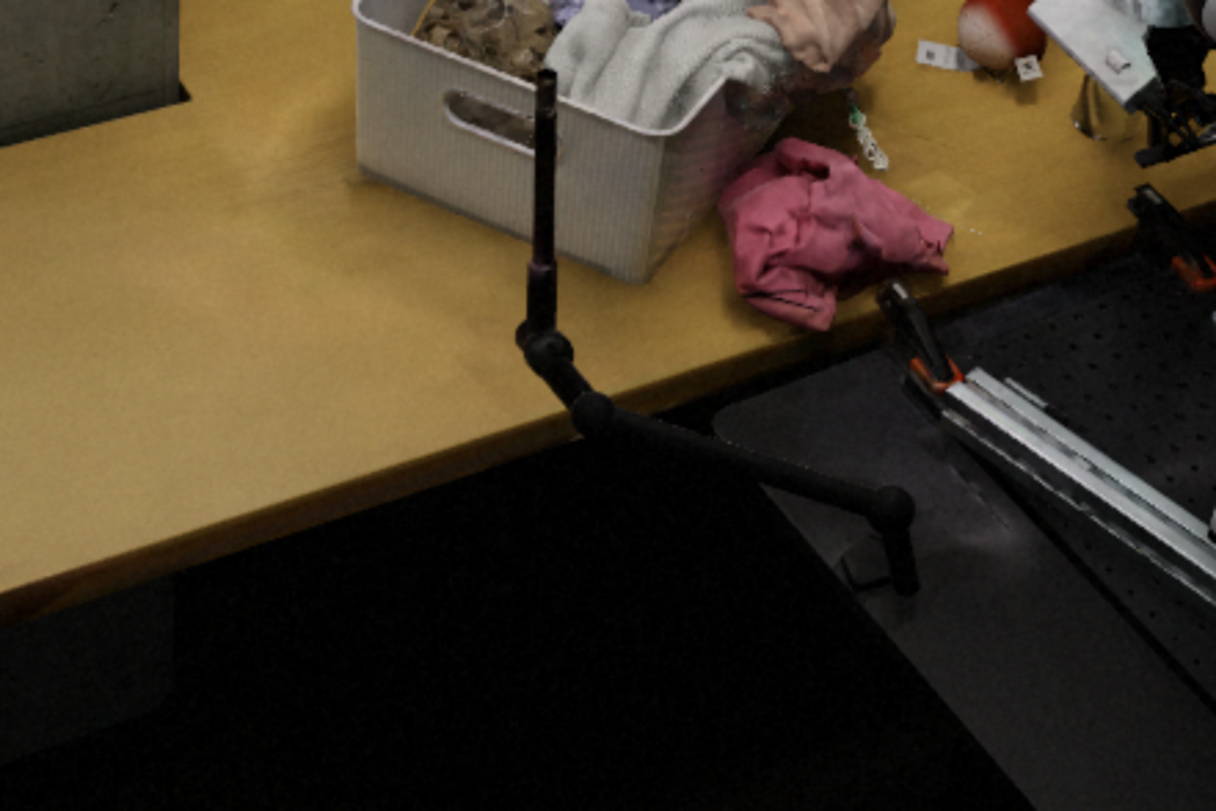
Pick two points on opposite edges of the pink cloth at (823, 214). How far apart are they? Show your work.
Actual span ≈ 14.2 cm
Endpoints: (787, 138), (860, 291)
Span in pixels = √((860 - 787)² + (291 - 138)²) = 170 px
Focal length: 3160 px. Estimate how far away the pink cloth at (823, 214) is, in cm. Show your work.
Distance from the camera = focal length · actual span / span in pixels = 3160 · 14.2 / 170 = 264.0 cm
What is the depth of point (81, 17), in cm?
250.2
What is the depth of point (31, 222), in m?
2.465
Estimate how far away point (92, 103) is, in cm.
255.8
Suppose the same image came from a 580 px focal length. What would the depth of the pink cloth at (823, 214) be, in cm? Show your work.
Distance from the camera = focal length · actual span / span in pixels = 580 · 14.2 / 170 = 48.4 cm
